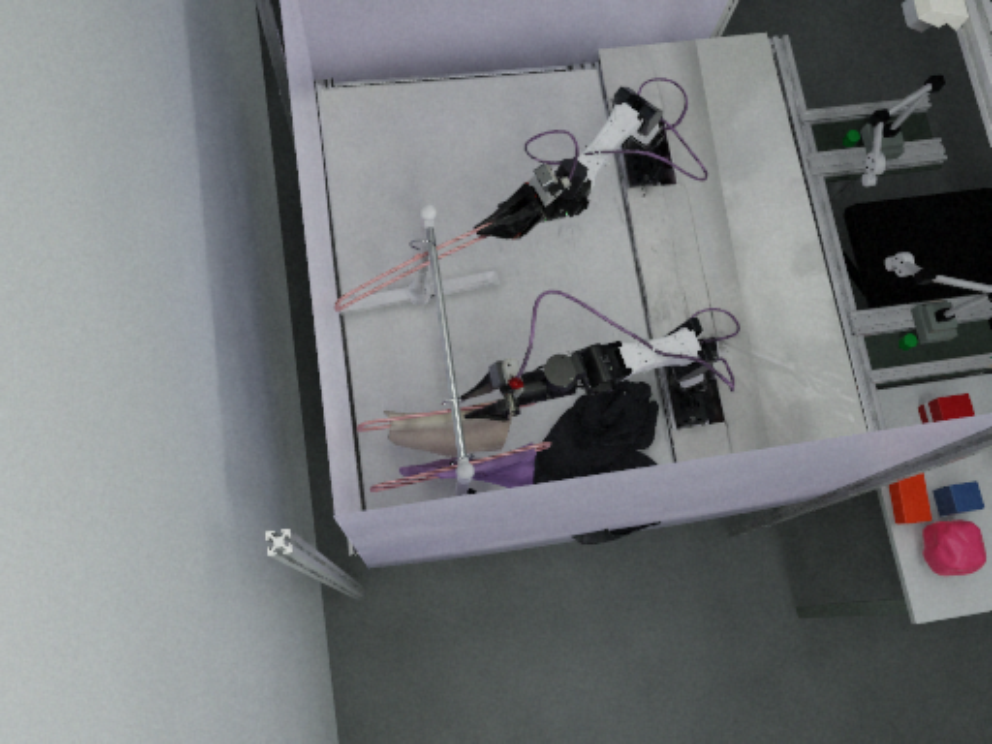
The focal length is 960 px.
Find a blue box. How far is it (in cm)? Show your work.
Pixel: (946, 502)
Opposite edges: (936, 504), (979, 493)
Span in pixels = √((979 − 936)² + (504 − 493)²) = 44 px
Real span ≈ 9.6 cm
Depth = focal length × real span / span in pixels = 960 × 9.6 / 44 = 209.5 cm
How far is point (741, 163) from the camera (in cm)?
243.3
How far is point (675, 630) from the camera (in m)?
2.873
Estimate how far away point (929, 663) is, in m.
2.902
